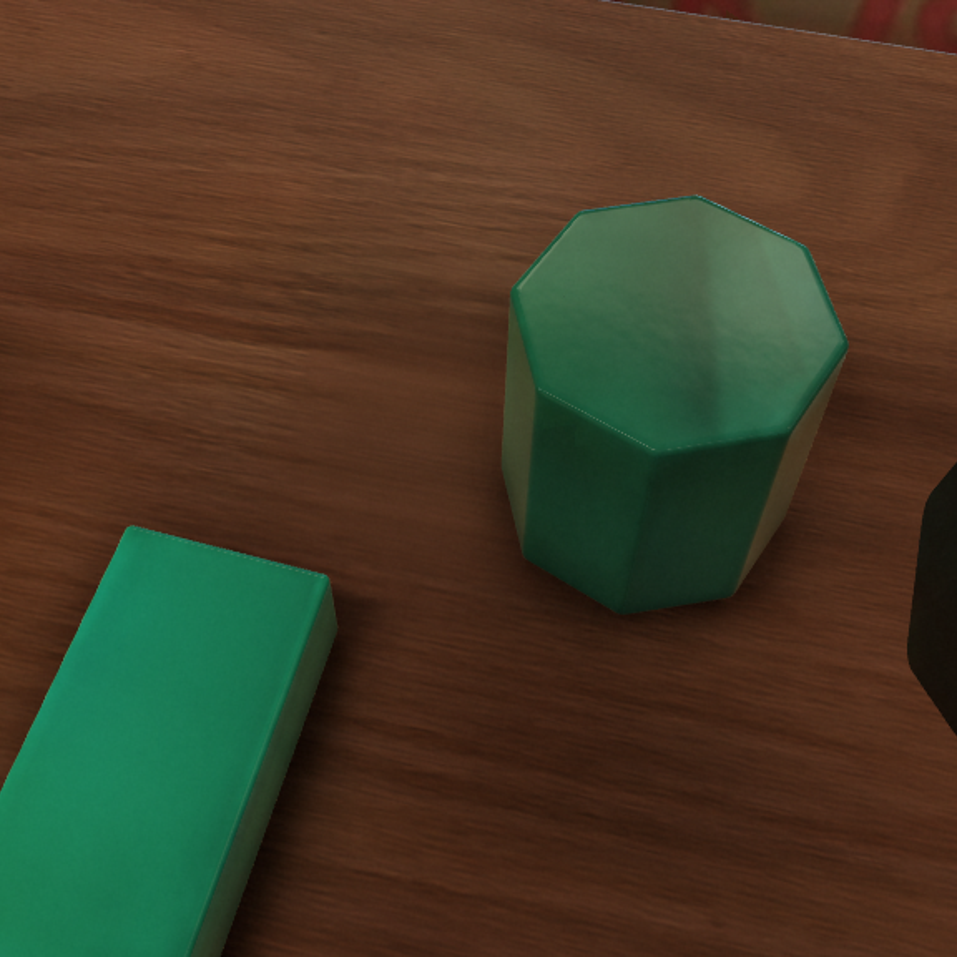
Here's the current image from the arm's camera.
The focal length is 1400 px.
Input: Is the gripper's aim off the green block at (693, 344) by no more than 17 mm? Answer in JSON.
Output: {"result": false}
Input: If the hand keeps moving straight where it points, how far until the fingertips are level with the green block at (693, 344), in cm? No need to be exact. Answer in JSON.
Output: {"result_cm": 8}
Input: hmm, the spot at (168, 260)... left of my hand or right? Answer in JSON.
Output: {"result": "left"}
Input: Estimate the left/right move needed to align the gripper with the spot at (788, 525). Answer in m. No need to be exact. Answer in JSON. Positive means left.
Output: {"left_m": -0.05}
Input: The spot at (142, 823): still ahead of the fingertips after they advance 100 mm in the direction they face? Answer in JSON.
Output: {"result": false}
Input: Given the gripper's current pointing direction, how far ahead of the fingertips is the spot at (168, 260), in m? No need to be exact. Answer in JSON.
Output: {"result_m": 0.14}
